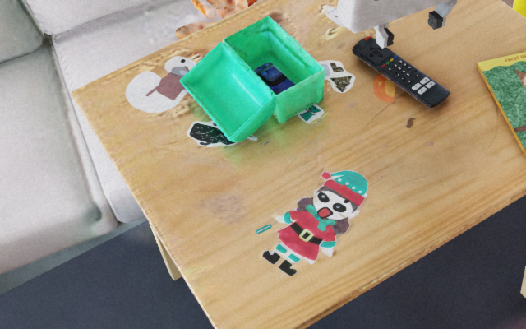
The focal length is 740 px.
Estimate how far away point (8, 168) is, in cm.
171.2
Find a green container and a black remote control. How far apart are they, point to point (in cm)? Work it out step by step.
Green container: at (246, 93), depth ≈ 99.7 cm
Black remote control: at (385, 61), depth ≈ 101.6 cm
Gap in the image plane ≈ 19.6 cm
Depth gap = 101.6 − 99.7 = 1.9 cm
Straight-line distance = √(gap in the image plane² + depth gap²) = √(19.6² + 1.9²) = 19.7 cm
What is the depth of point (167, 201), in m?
0.933
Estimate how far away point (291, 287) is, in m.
0.835
